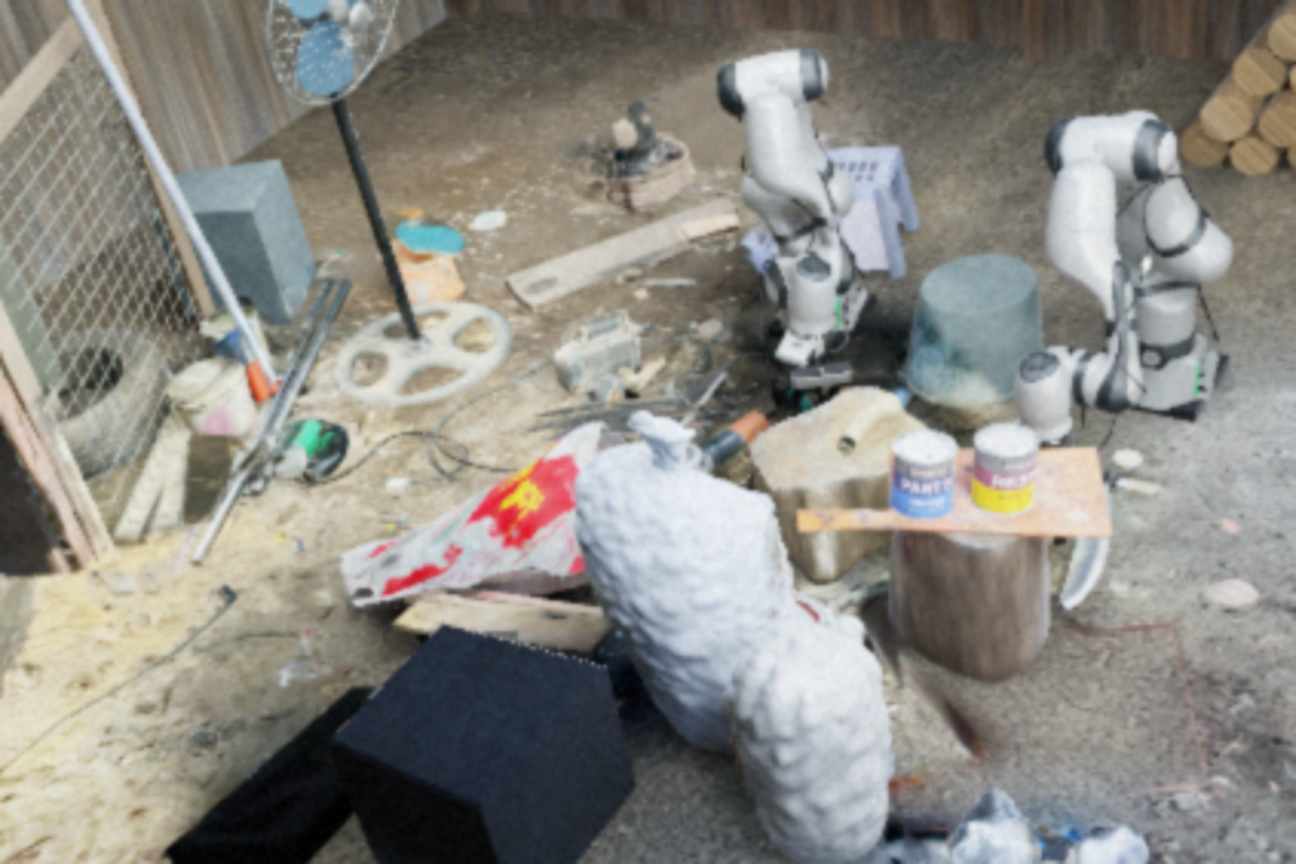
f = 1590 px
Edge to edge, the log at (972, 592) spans 0.26 m.
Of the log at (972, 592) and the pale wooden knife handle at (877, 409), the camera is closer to the log.
